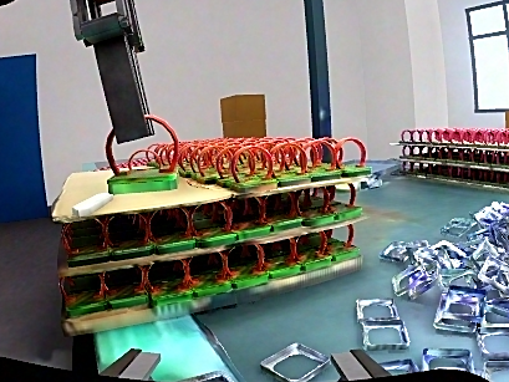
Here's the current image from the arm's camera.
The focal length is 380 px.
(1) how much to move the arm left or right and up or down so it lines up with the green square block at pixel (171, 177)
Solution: Left 4.7 cm, then up 8.7 cm.
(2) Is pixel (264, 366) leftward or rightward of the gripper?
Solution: Right.
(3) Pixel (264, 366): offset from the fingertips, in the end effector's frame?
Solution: Right 1.4 cm, then down 5.6 cm, then forward 15.5 cm.
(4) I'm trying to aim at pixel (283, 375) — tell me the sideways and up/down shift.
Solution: Right 2.8 cm, then down 6.3 cm.
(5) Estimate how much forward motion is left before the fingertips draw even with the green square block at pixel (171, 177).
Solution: About 9.0 cm.
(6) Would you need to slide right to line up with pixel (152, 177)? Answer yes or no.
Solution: No.
